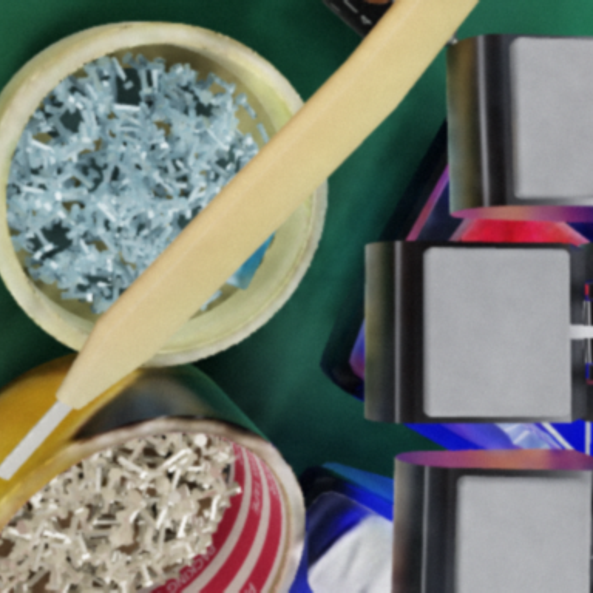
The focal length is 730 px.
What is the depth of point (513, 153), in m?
0.120
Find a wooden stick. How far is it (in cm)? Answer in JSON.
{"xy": [243, 206], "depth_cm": 12.2}
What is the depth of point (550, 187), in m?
0.118
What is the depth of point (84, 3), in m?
0.169
